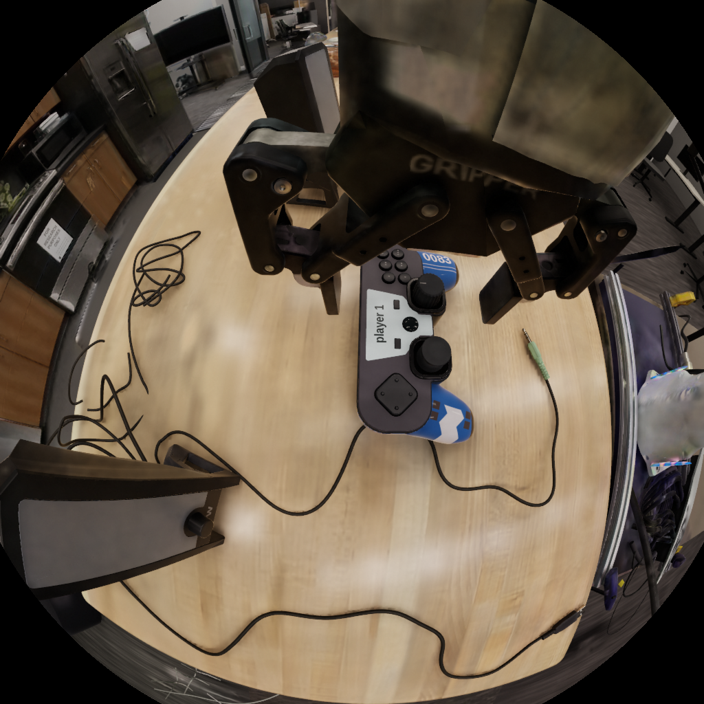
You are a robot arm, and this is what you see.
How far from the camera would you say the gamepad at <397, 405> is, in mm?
Maybe 160 millimeters.
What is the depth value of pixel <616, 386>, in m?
Roughly 0.314 meters.
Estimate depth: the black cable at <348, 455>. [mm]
It's 189 millimeters away.
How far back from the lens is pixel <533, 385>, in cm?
I'd say 20.4 centimeters.
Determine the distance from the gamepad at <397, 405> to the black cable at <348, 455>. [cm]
I get 5.9 centimeters.
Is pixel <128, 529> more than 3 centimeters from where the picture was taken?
yes
